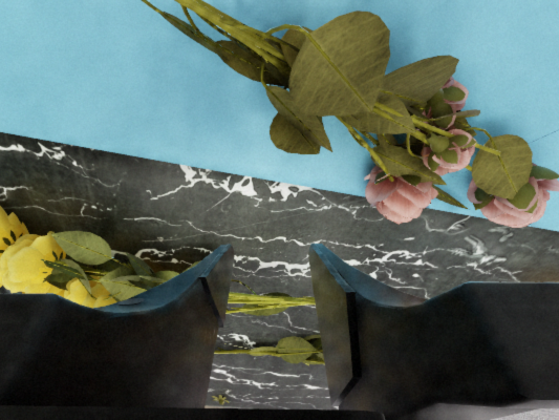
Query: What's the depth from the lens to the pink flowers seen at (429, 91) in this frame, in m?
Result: 0.160 m.
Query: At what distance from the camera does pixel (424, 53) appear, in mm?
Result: 183 mm.
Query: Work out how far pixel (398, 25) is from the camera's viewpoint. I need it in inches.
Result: 6.8 in.
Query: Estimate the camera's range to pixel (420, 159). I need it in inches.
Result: 7.6 in.
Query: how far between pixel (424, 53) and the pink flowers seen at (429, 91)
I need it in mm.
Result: 43 mm.
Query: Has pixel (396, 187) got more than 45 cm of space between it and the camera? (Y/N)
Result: N.
